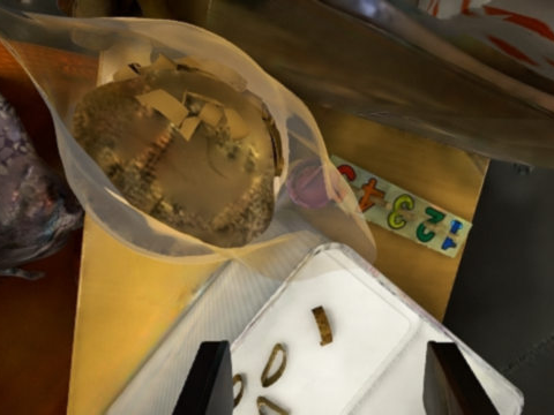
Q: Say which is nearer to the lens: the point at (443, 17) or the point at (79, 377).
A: Going with the point at (443, 17).
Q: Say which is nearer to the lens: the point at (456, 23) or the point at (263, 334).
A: Going with the point at (456, 23).
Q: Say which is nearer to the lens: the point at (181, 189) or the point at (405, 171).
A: Going with the point at (181, 189).
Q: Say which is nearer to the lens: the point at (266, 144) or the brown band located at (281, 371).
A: Going with the point at (266, 144).
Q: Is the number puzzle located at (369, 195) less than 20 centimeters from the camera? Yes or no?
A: No
